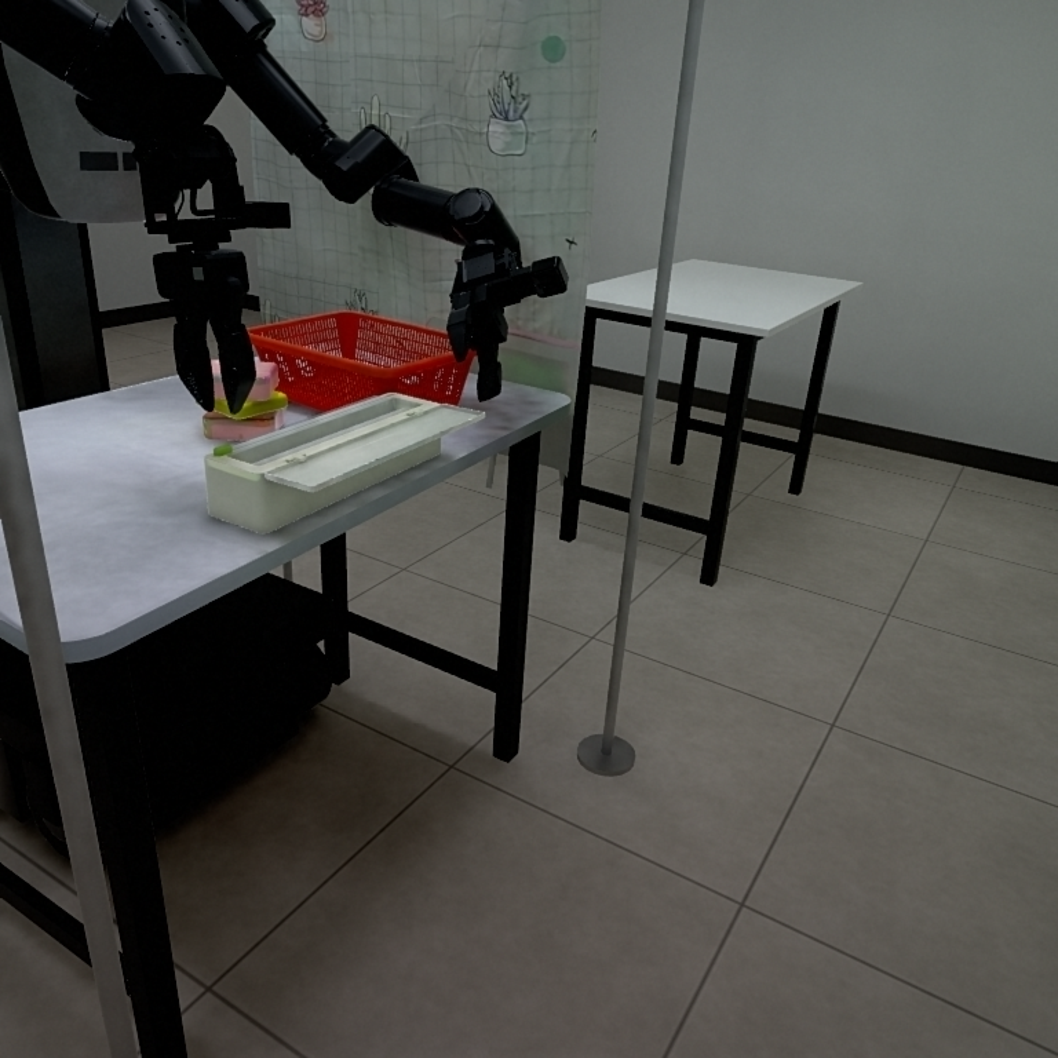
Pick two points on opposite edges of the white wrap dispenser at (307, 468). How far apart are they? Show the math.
Actual span ≈ 36.4 cm
Edge pixels: (206, 501), (484, 413)
Span in the image = √((484 - 206)² + (501 - 413)²) = 292 px
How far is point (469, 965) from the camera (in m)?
1.367
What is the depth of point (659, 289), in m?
1.430
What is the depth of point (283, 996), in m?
1.300
